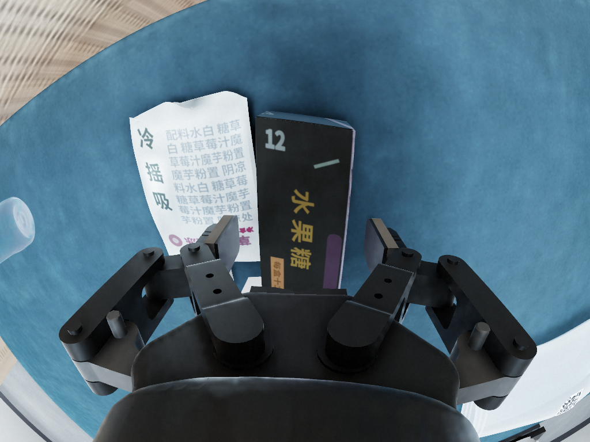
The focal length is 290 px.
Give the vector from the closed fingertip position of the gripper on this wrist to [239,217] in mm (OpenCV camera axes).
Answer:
(-39, -8, 26)

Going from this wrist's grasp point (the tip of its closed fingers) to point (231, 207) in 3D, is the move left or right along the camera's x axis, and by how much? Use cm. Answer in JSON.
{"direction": "left", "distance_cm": 4.3}

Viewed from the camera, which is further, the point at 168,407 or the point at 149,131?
the point at 149,131

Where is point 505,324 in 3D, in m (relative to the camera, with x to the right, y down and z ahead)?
(0.062, 0.031, 0.067)

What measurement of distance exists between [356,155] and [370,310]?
132 mm

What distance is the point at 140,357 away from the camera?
6.0 centimetres

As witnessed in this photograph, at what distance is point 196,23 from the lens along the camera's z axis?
5.95 inches

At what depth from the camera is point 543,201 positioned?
0.600 ft

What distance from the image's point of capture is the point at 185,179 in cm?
16.9

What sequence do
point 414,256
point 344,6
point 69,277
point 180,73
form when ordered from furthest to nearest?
1. point 69,277
2. point 180,73
3. point 344,6
4. point 414,256

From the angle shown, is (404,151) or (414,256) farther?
(404,151)

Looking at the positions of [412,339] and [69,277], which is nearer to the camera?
[412,339]

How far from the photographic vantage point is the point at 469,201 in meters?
0.188

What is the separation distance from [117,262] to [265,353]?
0.220 meters

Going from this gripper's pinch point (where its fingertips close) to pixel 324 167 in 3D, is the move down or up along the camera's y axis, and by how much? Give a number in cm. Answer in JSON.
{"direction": "up", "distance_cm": 3.4}

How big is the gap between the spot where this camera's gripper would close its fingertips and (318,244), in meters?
0.014

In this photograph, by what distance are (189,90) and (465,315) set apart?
0.632ft

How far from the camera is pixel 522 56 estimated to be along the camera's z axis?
0.142 m

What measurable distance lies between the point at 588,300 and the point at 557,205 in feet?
0.600

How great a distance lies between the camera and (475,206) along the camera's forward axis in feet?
0.620

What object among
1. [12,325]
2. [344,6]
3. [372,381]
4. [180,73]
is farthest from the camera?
[12,325]

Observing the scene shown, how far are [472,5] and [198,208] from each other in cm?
23.2

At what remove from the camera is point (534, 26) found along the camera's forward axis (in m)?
0.131

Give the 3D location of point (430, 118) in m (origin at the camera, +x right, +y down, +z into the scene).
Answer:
(0.088, -0.067, 0.168)

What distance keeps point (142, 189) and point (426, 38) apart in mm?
225

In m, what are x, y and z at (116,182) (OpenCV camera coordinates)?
(-0.139, -0.030, 0.196)

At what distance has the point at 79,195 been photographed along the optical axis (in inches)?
7.93
